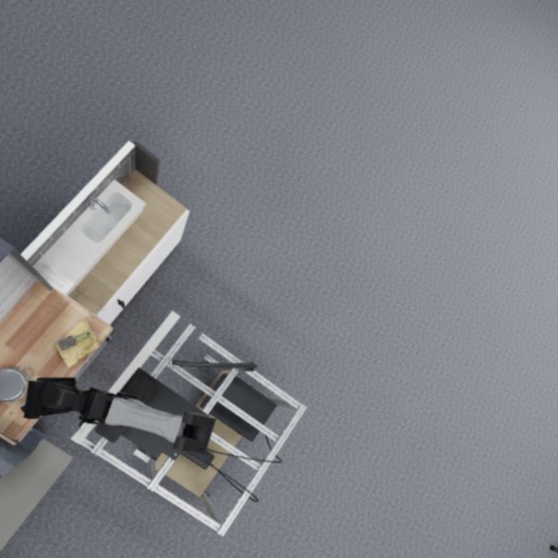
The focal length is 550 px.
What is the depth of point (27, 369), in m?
1.569
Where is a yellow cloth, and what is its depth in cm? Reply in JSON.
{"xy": [75, 353], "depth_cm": 161.1}
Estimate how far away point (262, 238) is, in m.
2.492
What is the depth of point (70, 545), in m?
2.051
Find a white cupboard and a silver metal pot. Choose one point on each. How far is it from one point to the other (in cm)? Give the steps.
White cupboard: at (132, 281), depth ≈ 188.2 cm
Silver metal pot: at (5, 385), depth ≈ 151.9 cm
Offset across the image ≈ 35.4 cm
Depth offset = 188.2 − 151.9 = 36.3 cm
Straight-line distance = √(offset across the image² + depth offset²) = √(35.4² + 36.3²) = 50.7 cm
